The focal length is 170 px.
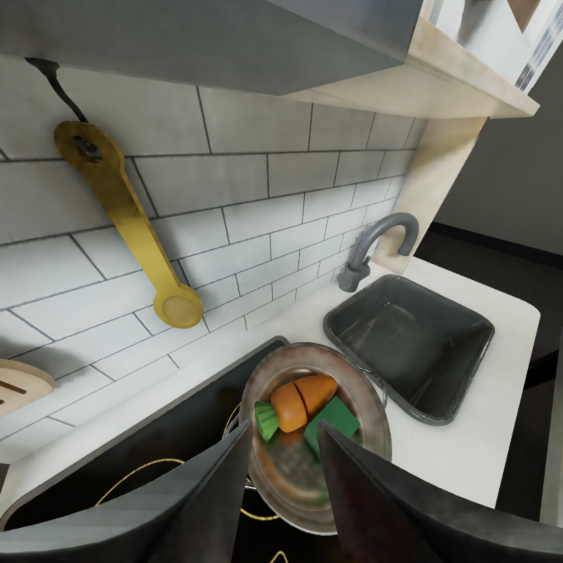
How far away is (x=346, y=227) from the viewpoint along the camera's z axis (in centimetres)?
28.5

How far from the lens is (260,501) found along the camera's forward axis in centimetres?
14.0

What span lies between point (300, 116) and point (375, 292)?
1.066 feet

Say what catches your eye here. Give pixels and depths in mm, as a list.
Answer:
- yellow spoon (174, 297): 145 mm
- tap spout (387, 224): 266 mm
- faucet (350, 281): 313 mm
- sink (441, 343): 319 mm
- orange toy carrot (286, 405): 157 mm

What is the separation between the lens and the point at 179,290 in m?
0.142

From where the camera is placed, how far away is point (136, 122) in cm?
10.0

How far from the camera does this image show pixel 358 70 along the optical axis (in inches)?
2.80

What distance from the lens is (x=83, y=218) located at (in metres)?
0.107

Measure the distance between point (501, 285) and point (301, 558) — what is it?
1.887 metres

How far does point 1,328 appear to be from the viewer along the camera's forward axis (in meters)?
0.111

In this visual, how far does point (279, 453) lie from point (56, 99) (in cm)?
28.2

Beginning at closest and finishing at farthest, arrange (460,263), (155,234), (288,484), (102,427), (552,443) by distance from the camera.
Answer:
(155,234), (288,484), (102,427), (552,443), (460,263)

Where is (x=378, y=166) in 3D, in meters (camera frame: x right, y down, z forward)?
(0.142, -0.168, 0.251)

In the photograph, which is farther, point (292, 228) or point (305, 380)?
point (292, 228)

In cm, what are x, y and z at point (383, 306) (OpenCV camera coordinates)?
(23.1, 5.6, 38.7)

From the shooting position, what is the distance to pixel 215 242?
16.6 cm

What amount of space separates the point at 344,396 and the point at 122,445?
0.228 metres
